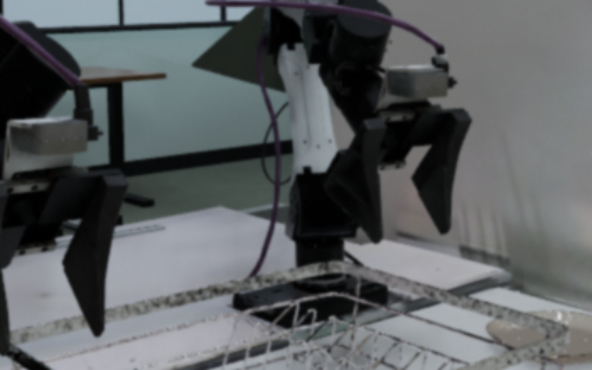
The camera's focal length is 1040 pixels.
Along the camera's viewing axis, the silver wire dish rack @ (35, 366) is 0.83 m out.
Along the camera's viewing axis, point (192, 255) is 1.56 m out.
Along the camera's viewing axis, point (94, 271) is 0.81 m out.
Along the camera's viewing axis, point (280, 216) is 1.95 m out.
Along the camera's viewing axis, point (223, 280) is 1.44 m out.
